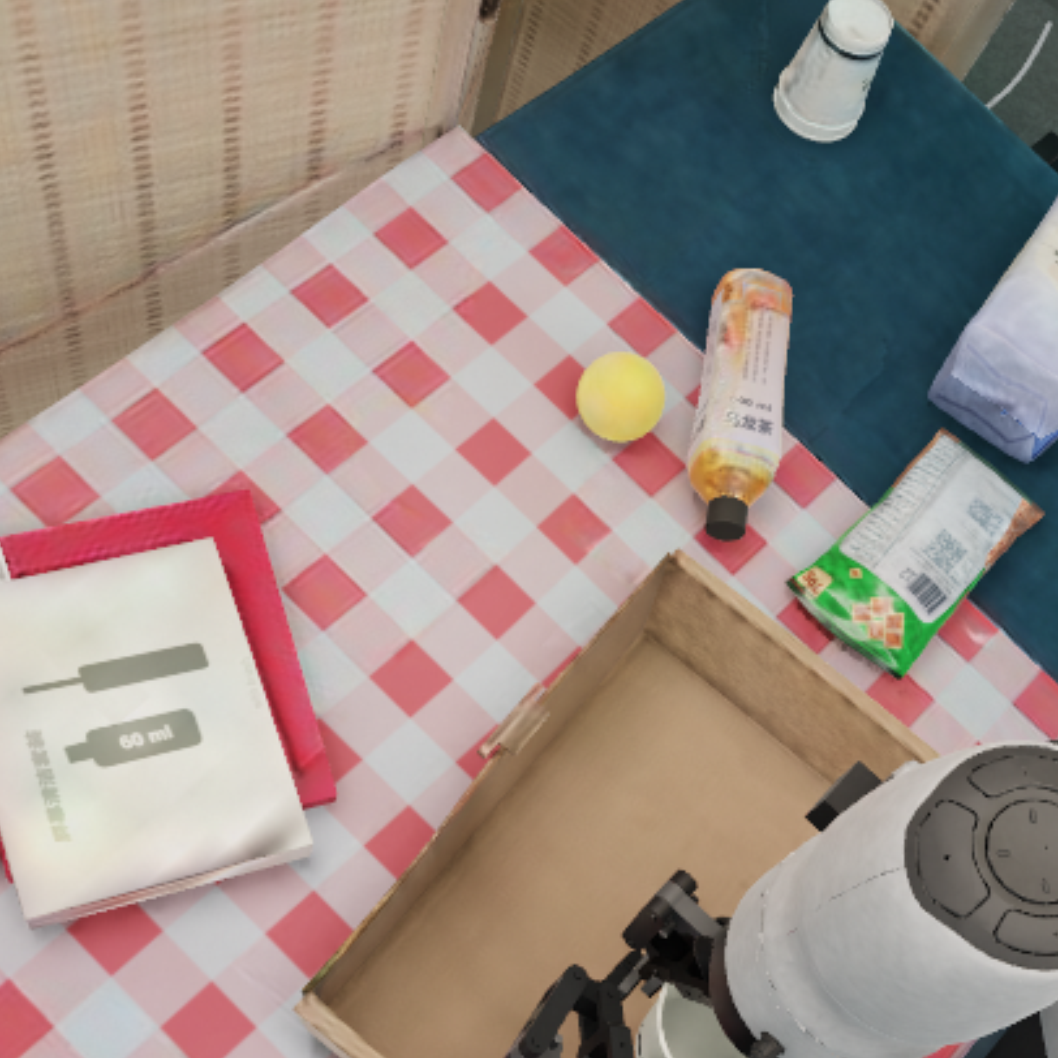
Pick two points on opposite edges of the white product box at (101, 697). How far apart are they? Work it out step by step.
Actual size ≈ 21.3 cm
Opposite edges: (59, 570), (167, 893)
Apparent size = √((167 − 59)² + (893 − 570)²) = 341 px
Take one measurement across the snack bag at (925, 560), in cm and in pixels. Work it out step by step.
Actual size ≈ 9.2 cm
Opposite edges: (868, 510), (966, 596)
Apparent size = √((966 − 868)² + (596 − 510)²) = 130 px
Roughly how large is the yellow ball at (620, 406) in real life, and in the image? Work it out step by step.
Actual size ≈ 6.0 cm
Opposite edges: (620, 351), (620, 439)
Apparent size = 439 − 351 = 88 px
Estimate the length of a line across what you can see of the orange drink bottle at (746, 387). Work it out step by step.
Actual size ≈ 5.9 cm
Opposite edges: (701, 384), (784, 390)
Apparent size = √((784 − 701)² + (390 − 384)²) = 83 px
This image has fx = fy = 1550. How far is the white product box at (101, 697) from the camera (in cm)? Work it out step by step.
Distance from the camera = focal length × actual size / apparent size = 1550 × 21.3 / 341 = 96.8 cm
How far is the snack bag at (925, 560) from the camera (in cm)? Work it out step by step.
Distance from the camera = focal length × actual size / apparent size = 1550 × 9.2 / 130 = 109.7 cm
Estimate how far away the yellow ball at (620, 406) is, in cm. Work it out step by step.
Distance from the camera = focal length × actual size / apparent size = 1550 × 6.0 / 88 = 105.7 cm
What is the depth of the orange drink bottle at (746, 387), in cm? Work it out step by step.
Distance from the camera = focal length × actual size / apparent size = 1550 × 5.9 / 83 = 110.2 cm
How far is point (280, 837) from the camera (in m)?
0.922
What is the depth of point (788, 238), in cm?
122.3
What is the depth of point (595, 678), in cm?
101.7
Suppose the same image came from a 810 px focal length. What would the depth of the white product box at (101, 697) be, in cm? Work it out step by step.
Distance from the camera = focal length × actual size / apparent size = 810 × 21.3 / 341 = 50.6 cm
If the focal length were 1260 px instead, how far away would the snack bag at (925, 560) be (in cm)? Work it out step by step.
Distance from the camera = focal length × actual size / apparent size = 1260 × 9.2 / 130 = 89.2 cm
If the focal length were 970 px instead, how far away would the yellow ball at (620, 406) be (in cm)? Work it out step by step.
Distance from the camera = focal length × actual size / apparent size = 970 × 6.0 / 88 = 66.1 cm
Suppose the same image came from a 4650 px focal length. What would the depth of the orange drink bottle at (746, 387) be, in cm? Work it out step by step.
Distance from the camera = focal length × actual size / apparent size = 4650 × 5.9 / 83 = 330.5 cm
